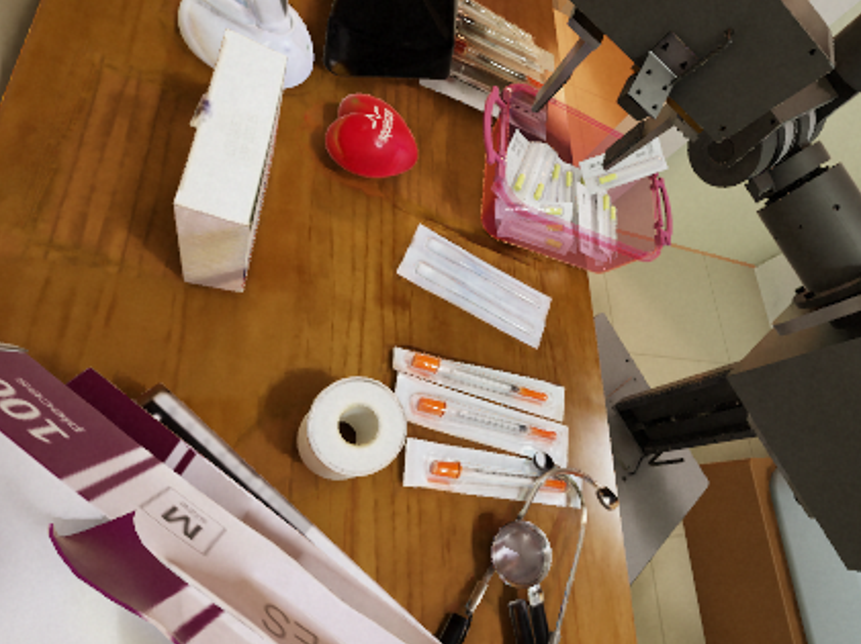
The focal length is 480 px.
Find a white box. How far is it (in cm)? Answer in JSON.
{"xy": [221, 230], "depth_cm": 25.9}
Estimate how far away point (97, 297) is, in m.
0.291
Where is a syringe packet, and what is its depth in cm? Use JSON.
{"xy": [459, 420], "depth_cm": 36.5}
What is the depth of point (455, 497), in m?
0.355
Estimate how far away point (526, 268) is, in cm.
46.3
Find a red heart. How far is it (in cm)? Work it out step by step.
Pixel: (358, 131)
Endpoints: (357, 173), (391, 106)
Span in pixels = √((391 − 357)² + (173 − 106)²) = 75 px
Physical span ≈ 6.2 cm
Distance = focal length × physical span ÷ span in pixels = 480 × 6.2 ÷ 75 = 39.7 cm
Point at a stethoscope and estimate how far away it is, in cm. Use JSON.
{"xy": [530, 546], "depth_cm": 32.8}
